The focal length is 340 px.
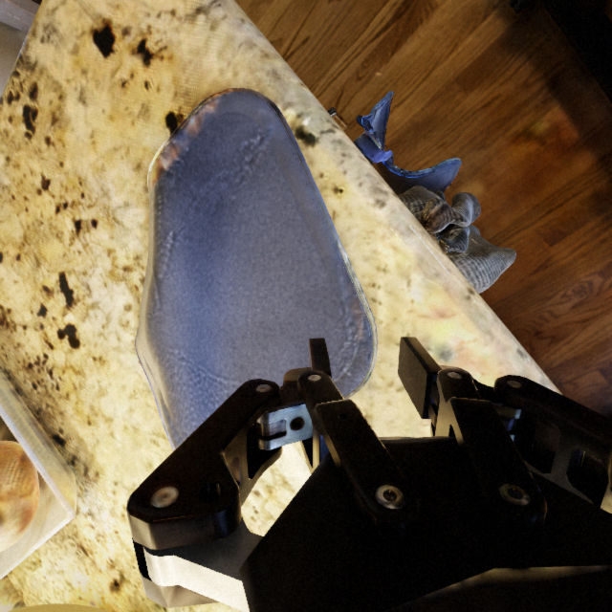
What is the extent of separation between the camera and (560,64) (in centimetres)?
84.0

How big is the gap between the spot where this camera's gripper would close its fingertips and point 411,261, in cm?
5.8

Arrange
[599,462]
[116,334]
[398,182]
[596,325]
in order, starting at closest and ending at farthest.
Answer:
1. [599,462]
2. [116,334]
3. [398,182]
4. [596,325]

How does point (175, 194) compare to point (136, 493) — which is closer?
point (136, 493)

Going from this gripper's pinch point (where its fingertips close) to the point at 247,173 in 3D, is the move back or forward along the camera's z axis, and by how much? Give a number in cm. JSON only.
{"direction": "forward", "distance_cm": 3.4}

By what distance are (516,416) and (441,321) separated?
0.075 meters

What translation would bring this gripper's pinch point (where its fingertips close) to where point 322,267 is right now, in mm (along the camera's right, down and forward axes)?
(-18, -47, 28)

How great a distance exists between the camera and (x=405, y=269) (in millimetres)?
187

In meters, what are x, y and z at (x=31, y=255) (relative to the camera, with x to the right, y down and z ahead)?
(-0.239, -0.044, 0.298)

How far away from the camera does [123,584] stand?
0.345m

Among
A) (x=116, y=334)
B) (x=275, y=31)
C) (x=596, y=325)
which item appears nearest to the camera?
(x=116, y=334)

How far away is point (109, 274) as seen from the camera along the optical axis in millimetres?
268

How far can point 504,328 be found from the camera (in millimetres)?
184

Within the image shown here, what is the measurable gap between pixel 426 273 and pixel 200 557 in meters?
0.158

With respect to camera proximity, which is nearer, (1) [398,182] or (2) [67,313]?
(2) [67,313]

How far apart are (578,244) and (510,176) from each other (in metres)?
0.249

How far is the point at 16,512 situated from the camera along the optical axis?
300 millimetres

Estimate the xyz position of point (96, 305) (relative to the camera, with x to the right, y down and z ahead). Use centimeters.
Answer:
(-17.2, 0.0, 28.0)

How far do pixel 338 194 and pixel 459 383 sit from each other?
0.397 ft

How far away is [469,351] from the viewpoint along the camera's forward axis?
0.183 metres

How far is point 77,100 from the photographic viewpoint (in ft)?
0.807

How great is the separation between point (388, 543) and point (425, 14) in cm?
122.7

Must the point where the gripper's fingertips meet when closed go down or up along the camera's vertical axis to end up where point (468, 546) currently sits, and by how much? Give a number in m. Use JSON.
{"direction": "down", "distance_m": 0.022}

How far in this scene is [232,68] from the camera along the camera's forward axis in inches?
7.88

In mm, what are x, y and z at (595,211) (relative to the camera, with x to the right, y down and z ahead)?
(735, -239, 871)

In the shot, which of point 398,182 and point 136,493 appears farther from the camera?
point 398,182

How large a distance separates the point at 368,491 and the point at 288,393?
0.057 metres
